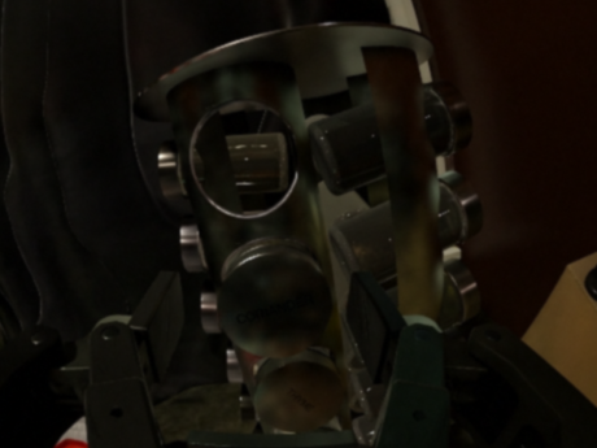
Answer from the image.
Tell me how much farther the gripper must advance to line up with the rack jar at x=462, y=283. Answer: approx. 4.2 centimeters
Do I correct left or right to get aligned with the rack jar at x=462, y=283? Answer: right
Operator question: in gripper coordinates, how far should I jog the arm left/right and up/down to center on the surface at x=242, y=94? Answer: left by 1.0 centimeters, up by 7.3 centimeters
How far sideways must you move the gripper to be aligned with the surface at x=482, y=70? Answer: right by 25.7 centimeters
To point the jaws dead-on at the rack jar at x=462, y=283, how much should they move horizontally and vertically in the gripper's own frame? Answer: right by 12.0 centimeters, down by 2.6 centimeters
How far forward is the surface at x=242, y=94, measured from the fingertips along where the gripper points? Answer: approx. 1.8 centimeters
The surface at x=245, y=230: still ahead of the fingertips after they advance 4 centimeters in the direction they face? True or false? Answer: false
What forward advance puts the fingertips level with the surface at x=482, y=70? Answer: approx. 22.1 centimeters
